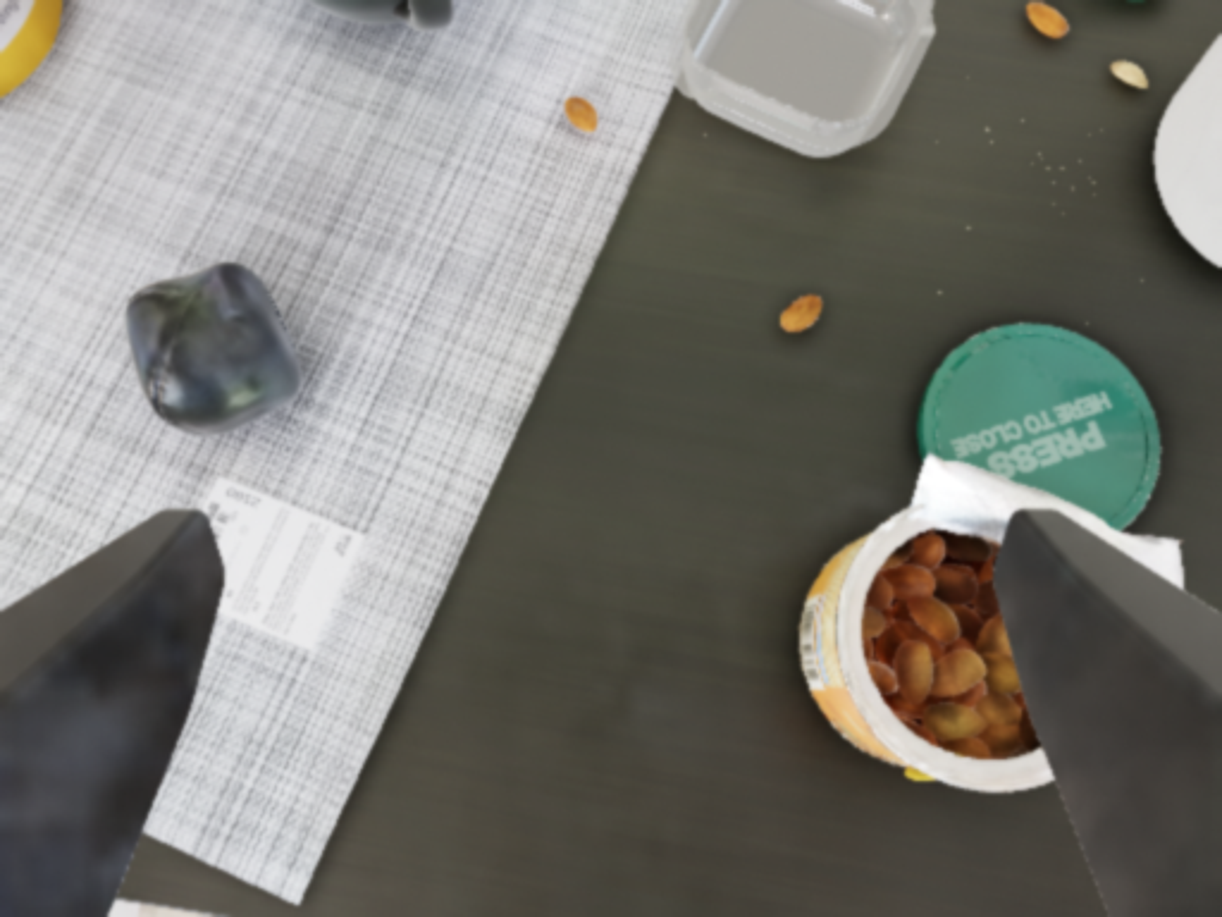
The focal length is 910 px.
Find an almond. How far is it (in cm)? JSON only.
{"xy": [958, 674], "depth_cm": 28.6}
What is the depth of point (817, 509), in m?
0.338
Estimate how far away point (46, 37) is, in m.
0.379
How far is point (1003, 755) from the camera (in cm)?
29.2
